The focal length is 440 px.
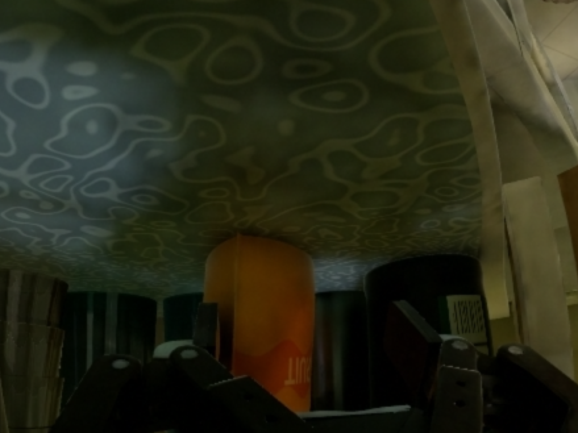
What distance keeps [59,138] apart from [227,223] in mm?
74

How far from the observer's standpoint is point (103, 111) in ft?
0.28

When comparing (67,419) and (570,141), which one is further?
(570,141)

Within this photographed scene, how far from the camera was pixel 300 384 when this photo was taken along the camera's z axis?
0.17 metres

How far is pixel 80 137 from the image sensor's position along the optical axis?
0.09m

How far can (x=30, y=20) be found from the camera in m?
0.06

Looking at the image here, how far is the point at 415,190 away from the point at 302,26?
8.1cm

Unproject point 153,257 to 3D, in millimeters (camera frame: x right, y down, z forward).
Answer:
(-62, 18, 191)

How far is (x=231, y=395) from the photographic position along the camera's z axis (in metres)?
0.09

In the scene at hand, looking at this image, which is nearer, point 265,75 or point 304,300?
point 265,75

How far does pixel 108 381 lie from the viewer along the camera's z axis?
95mm

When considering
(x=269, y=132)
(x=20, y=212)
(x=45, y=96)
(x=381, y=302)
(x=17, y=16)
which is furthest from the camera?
(x=381, y=302)

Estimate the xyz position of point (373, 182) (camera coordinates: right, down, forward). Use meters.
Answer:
(0.025, -0.010, 0.130)

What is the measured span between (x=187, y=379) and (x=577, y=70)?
30.13 inches

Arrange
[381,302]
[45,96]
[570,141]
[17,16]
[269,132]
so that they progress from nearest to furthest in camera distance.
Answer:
[17,16], [45,96], [269,132], [381,302], [570,141]

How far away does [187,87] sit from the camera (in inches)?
3.22

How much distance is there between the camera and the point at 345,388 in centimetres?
26.5

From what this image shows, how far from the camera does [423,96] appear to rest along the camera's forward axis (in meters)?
0.09

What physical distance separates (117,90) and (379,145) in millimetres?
64

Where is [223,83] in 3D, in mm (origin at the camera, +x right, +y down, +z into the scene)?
(-12, -26, 82)

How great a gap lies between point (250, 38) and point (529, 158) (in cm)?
33.0

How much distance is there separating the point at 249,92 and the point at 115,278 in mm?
177
